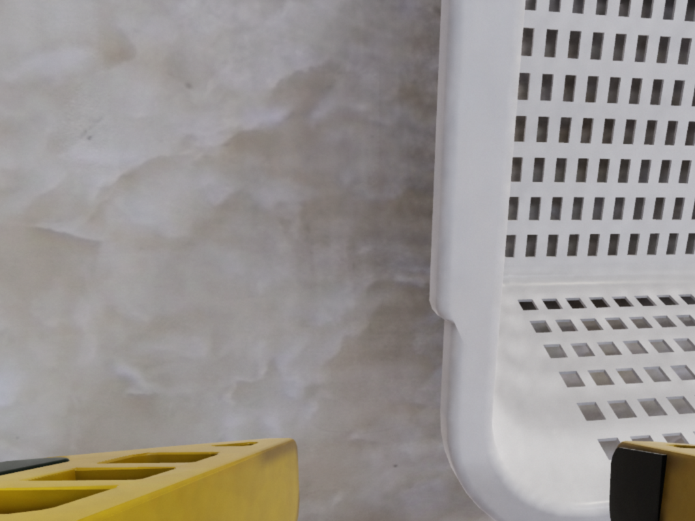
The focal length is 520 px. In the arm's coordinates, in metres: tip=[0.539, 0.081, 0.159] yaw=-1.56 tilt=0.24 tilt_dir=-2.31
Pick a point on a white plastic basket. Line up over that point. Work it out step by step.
White plastic basket: at (556, 470)
Spot straight below the gripper: (374, 258)
Error right in the image ≈ 0.038 m
Error up in the image ≈ -0.033 m
Image right, in the arm's axes = (cos(yaw), sin(yaw)) = (cos(-1.56), sin(-1.56)) = (0.011, -1.000)
Image up, in the arm's axes = (-sin(yaw), cos(yaw)) = (1.000, 0.011)
Move = error right × image right + error up × image up = 0.038 × (0.011, -1.000) + (-0.033) × (1.000, 0.011) = (-0.033, -0.038) m
Target = tip + move = (0.539, 0.081) + (-0.033, -0.038) = (0.506, 0.043) m
Distance to move = √((-0.033)² + (-0.038)²) = 0.050 m
Lined up before the move (within 0.02 m)? 0.050 ≥ 0.02, so no
